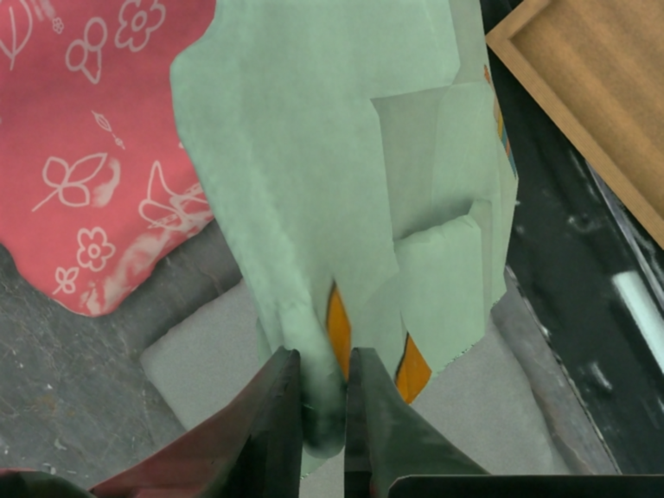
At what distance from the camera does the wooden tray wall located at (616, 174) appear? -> It's 339 mm away.
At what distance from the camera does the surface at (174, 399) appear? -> It's 458 mm away.
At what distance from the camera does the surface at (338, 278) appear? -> It's 165 mm away.
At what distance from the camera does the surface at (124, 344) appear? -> It's 492 mm away.
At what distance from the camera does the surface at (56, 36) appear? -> It's 417 mm away.
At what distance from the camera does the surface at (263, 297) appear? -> It's 148 mm away.
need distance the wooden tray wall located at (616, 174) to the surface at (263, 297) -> approx 246 mm
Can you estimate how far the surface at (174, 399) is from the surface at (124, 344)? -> Just about 61 mm.
